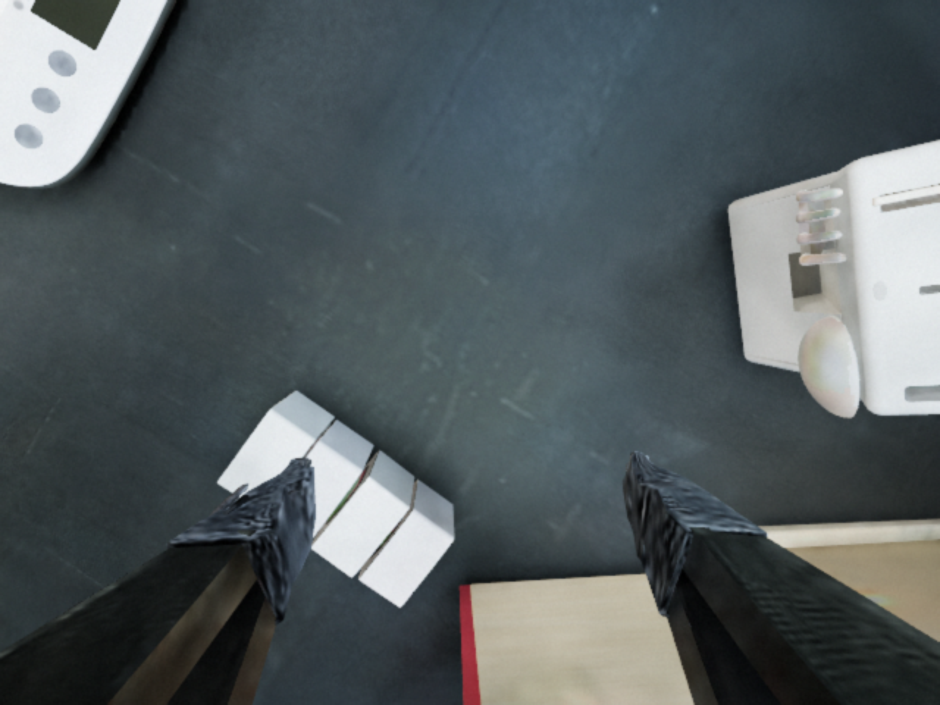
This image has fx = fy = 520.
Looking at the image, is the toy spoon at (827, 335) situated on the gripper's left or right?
right
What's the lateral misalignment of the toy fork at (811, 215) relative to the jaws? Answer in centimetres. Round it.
10 cm right
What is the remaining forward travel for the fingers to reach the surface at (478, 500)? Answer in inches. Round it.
approximately 3 in
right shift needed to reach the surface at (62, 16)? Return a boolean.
false
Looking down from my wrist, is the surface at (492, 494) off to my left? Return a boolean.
false
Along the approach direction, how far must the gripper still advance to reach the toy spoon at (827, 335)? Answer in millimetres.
approximately 43 mm
